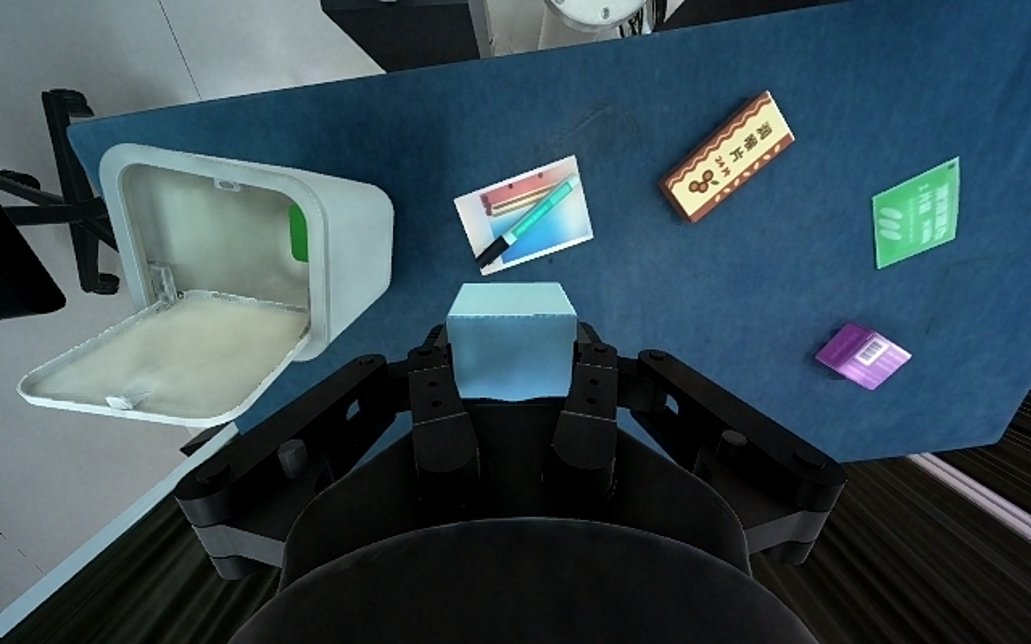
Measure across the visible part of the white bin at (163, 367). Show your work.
True span: about 16.4 cm
Edges: (189, 426), (231, 159)
Span in the image = sqrt((231 - 189)^2 + (426 - 159)^2) = 270 px
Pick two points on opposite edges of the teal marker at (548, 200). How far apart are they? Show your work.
True span: about 10.1 cm
Edges: (505, 239), (576, 176)
Span in the image = sqrt((576 - 505)^2 + (239 - 176)^2) = 95 px
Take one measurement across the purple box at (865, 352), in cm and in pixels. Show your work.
True span: about 6.5 cm
Edges: (849, 378), (878, 333)
Span in the image = sqrt((878 - 849)^2 + (378 - 333)^2) = 54 px
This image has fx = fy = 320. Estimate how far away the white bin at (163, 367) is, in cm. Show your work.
Distance = focal length * true span / span in the image = 320 * 16.4 / 270 = 19.4 cm
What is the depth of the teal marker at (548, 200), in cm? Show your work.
Distance = focal length * true span / span in the image = 320 * 10.1 / 95 = 34.0 cm
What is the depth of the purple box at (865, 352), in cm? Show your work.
Distance = focal length * true span / span in the image = 320 * 6.5 / 54 = 38.5 cm
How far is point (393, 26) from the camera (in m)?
0.337
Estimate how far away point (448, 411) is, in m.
0.075
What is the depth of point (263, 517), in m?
0.064
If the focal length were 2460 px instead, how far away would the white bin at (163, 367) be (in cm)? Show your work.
Distance = focal length * true span / span in the image = 2460 * 16.4 / 270 = 149.4 cm
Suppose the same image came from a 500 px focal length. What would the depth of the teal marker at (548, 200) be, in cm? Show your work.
Distance = focal length * true span / span in the image = 500 * 10.1 / 95 = 53.2 cm
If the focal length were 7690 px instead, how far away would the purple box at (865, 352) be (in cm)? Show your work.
Distance = focal length * true span / span in the image = 7690 * 6.5 / 54 = 925.6 cm
